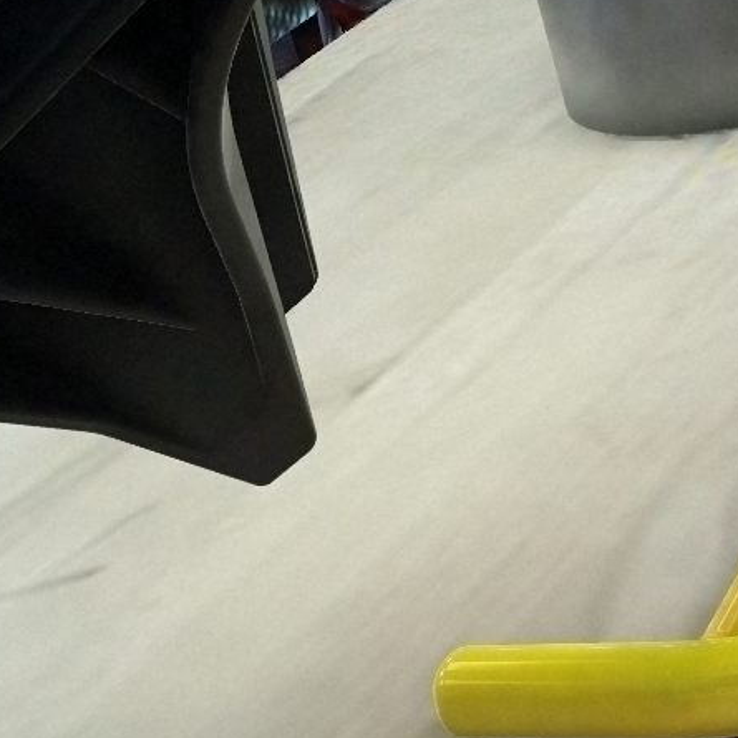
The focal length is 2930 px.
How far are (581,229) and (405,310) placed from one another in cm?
4.4

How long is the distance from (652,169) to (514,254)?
46mm

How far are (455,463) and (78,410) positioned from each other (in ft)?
0.492

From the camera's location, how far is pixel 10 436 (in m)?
0.597

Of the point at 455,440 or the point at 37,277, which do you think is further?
the point at 455,440

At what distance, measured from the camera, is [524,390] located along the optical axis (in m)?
0.542

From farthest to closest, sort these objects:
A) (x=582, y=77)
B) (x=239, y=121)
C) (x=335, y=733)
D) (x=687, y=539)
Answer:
1. (x=582, y=77)
2. (x=687, y=539)
3. (x=335, y=733)
4. (x=239, y=121)

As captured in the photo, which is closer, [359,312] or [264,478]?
[264,478]

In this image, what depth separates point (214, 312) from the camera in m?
0.370

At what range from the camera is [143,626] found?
492mm

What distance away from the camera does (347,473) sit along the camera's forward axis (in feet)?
1.735

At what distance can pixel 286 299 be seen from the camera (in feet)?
1.364

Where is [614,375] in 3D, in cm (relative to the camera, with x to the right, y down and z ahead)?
(4.5, 0.1, 53.7)

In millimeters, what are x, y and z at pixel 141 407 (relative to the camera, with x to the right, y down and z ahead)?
(-30, 5, 384)

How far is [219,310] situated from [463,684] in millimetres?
75

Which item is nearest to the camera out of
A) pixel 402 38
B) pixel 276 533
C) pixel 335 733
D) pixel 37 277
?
pixel 37 277

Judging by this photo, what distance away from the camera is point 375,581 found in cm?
48.2

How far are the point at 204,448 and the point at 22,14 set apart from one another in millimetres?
85

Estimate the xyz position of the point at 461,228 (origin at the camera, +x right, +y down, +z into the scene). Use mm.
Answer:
(20, -31, 641)

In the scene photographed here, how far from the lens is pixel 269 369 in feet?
1.240

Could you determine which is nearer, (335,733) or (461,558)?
(335,733)

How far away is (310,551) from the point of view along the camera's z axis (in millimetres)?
501
